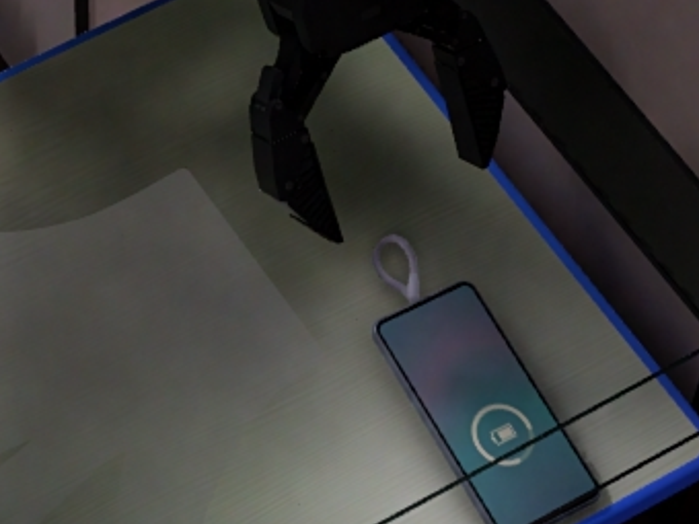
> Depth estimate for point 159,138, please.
The camera depth at point 159,138 is 6.2 feet.
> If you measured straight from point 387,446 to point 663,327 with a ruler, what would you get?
As the crow flies, point 387,446 to point 663,327 is 0.6 feet.
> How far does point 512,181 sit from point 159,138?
The distance separating point 159,138 and point 512,181 is roughly 0.7 feet.
